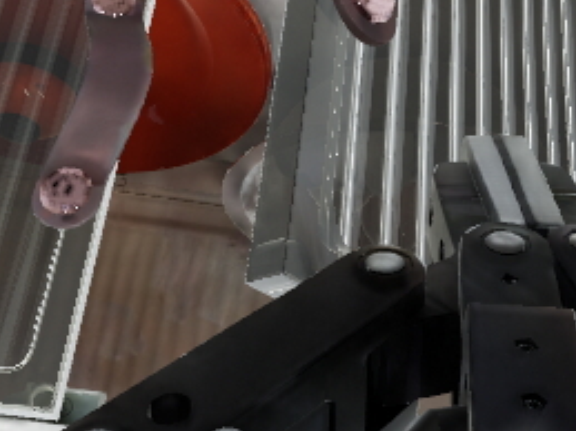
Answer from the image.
From this vantage point, how far off is the spot at pixel (370, 278) in centimeters? A rough figure will do. Don't use digits. Twelve centimetres
Give me the depth of the spot at pixel (574, 383). [centimeters] A rough figure will do. Don't use digits. Nine centimetres
How much deeper does the spot at pixel (256, 32) sit in the image than the spot at pixel (416, 363) in centimeters? A rough figure will do. Don't use digits. Thirty-one centimetres
Calculate the distance from the spot at pixel (574, 383) to the spot at pixel (343, 292). [centimeters] A rough figure will do. Don't use digits. Three centimetres
